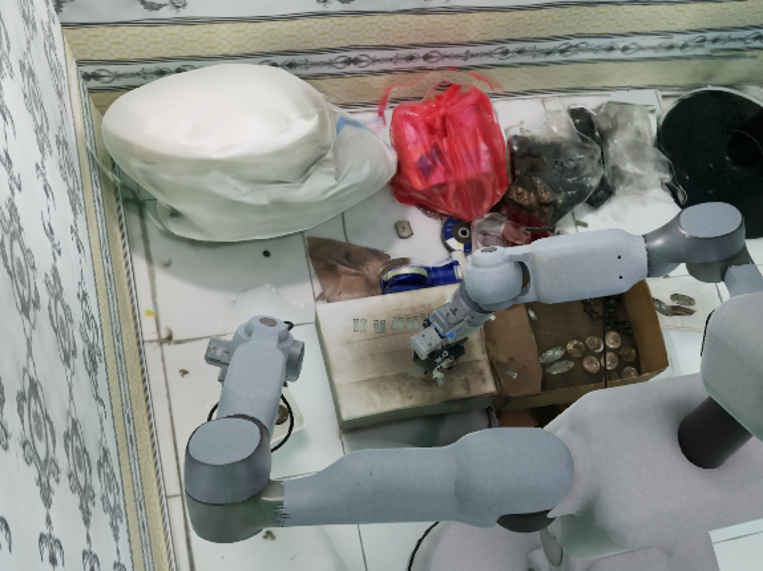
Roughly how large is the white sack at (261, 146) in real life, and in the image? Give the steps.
Physical size ≈ 46.9 cm
Opposite edges: (131, 177), (363, 123)
Size in the image = √((363 - 131)² + (177 - 123)²) = 238 px
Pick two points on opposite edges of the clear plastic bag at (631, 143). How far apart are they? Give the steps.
Physical size ≈ 24.9 cm
Opposite edges: (616, 100), (650, 196)
Size in the image = √((650 - 616)² + (196 - 100)²) = 102 px
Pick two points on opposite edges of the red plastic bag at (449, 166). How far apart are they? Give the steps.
Physical size ≈ 28.7 cm
Opposite edges: (449, 81), (449, 216)
Size in the image = 216 - 81 = 135 px
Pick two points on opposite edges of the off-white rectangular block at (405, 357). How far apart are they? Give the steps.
Physical size ≈ 25.7 cm
Opposite edges: (395, 293), (414, 415)
Size in the image = √((414 - 395)² + (415 - 293)²) = 123 px
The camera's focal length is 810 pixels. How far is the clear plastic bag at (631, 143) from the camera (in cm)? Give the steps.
Distance = focal length · physical size / size in the image = 810 · 24.9 / 102 = 197.7 cm
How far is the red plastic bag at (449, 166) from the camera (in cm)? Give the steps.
Distance = focal length · physical size / size in the image = 810 · 28.7 / 135 = 172.2 cm
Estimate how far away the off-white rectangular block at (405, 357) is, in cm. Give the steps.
Distance = focal length · physical size / size in the image = 810 · 25.7 / 123 = 169.2 cm
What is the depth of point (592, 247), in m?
1.27
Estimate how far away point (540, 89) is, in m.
2.00
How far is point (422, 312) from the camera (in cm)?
169.0
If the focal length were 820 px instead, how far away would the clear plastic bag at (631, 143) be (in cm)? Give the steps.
Distance = focal length · physical size / size in the image = 820 · 24.9 / 102 = 200.2 cm
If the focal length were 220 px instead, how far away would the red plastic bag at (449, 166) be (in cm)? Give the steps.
Distance = focal length · physical size / size in the image = 220 · 28.7 / 135 = 46.8 cm
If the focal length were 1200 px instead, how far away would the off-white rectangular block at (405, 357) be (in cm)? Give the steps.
Distance = focal length · physical size / size in the image = 1200 · 25.7 / 123 = 250.7 cm
